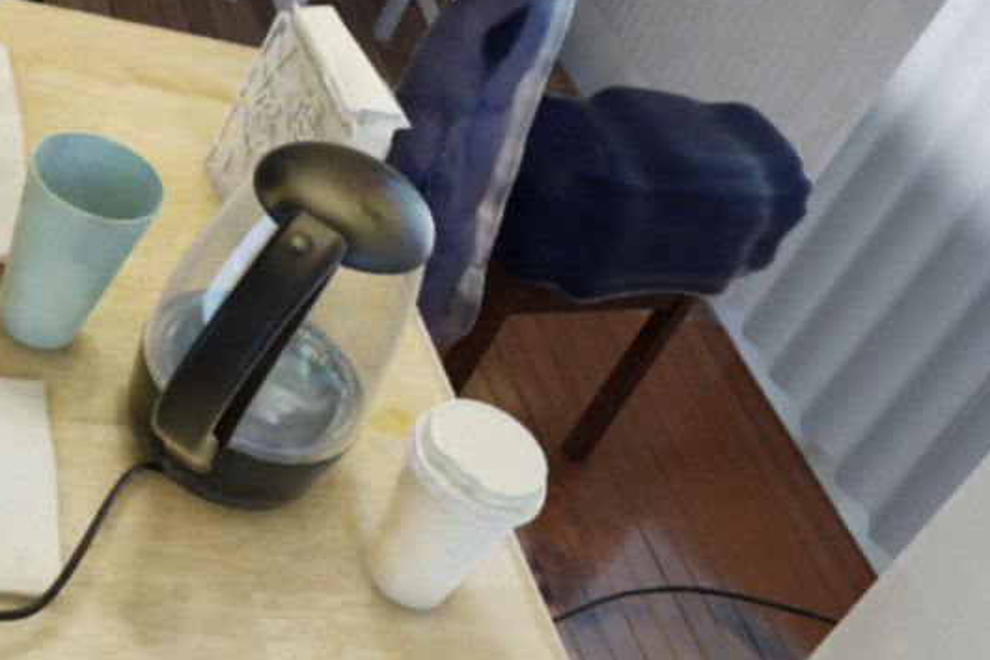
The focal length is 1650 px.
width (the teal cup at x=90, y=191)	7.5cm
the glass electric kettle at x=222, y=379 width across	14.7cm
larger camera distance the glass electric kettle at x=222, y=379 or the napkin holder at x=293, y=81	the napkin holder
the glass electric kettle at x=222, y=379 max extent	22.9cm
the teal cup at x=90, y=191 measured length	14.1cm
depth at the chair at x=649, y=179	220.3cm
